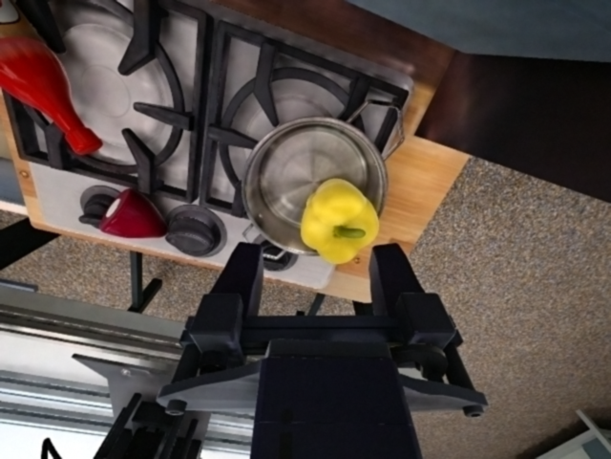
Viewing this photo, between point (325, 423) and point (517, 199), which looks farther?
point (517, 199)

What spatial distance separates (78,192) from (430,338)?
0.289 metres

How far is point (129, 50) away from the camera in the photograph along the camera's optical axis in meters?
0.151

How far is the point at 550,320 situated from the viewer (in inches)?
42.80

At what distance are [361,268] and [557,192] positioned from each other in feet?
3.044

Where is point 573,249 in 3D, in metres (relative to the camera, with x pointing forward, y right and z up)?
(0.899, 0.988, -0.072)

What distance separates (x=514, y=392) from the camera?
1375 mm

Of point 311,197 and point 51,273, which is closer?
point 311,197

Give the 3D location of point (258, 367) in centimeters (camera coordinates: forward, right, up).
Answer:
(6.3, -1.2, -3.6)

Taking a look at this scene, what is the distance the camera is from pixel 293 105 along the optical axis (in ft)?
0.585

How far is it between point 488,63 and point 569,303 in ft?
4.641

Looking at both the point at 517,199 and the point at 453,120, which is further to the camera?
the point at 517,199

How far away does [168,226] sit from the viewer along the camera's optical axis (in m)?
0.233

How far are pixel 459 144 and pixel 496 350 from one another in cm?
148.7

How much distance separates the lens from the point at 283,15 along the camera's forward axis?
168 millimetres

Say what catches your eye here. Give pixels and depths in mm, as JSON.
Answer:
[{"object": "yellow fruit", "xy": [335, 223], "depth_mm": 152}, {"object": "stove knob", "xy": [200, 242], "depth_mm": 219}, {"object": "silver pot", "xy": [286, 155], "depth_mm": 181}]

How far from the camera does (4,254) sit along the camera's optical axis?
34.5cm

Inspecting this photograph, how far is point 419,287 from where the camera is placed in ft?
0.334
